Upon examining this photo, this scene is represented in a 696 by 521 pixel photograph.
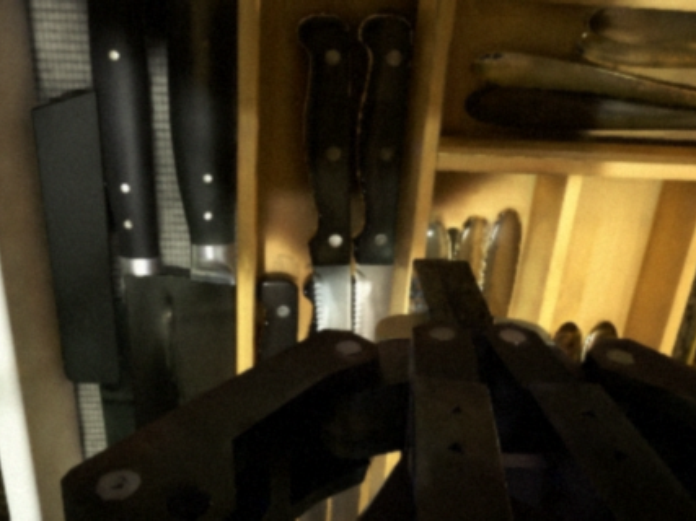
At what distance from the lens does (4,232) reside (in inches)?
9.78

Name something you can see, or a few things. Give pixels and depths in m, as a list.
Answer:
- blade guard (98, 352): 0.321 m
- utensil (538, 108): 0.279 m
- steak knife (380, 101): 0.279 m

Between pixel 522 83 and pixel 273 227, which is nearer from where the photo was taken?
pixel 522 83

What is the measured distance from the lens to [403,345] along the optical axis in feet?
0.437

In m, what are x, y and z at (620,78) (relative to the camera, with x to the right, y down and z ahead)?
(0.110, -0.073, 0.274)

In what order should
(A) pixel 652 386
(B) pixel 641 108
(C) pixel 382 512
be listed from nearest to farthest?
(C) pixel 382 512, (A) pixel 652 386, (B) pixel 641 108

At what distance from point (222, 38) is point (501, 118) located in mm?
119

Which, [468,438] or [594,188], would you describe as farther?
[594,188]

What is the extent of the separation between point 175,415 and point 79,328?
23.4 centimetres

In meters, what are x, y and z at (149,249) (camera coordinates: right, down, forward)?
(-0.090, -0.005, 0.301)

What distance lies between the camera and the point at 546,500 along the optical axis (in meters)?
0.106

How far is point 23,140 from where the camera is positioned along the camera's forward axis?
0.267 meters

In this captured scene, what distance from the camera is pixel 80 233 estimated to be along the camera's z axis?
0.961 feet

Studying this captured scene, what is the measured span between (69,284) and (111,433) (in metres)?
0.092

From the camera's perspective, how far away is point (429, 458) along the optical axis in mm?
88

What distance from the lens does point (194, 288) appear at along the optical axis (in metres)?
0.314

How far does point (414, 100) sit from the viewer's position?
0.888ft

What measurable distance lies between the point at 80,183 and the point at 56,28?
6.3cm
